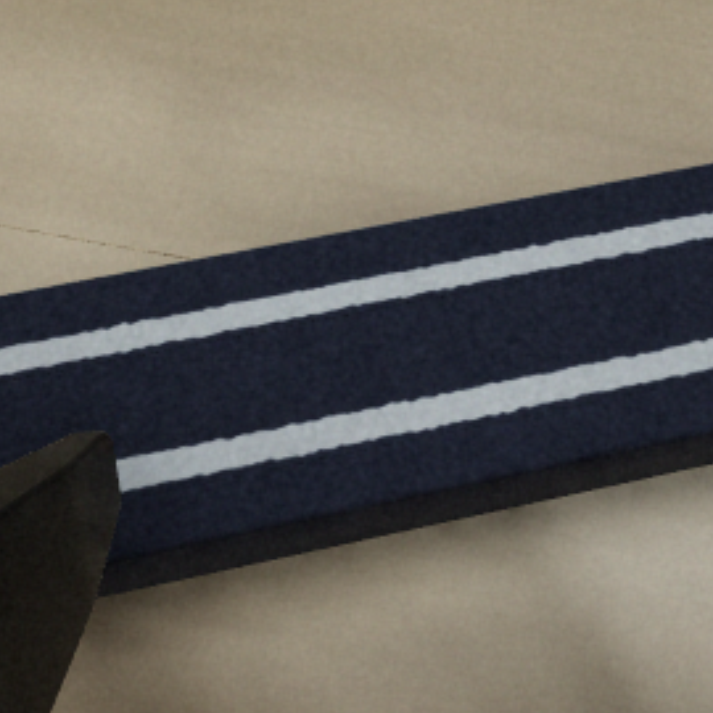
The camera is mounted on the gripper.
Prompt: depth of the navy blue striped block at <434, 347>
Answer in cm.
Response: I'd estimate 15.0 cm.

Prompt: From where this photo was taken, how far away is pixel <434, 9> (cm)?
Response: 21.6 cm.

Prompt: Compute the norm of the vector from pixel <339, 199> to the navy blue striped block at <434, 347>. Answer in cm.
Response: About 6.3 cm apart.

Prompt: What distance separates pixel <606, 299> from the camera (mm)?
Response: 151 mm from the camera.

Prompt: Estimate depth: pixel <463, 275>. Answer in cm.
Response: It's roughly 15.4 cm from the lens.

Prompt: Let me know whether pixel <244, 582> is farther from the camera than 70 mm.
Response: yes

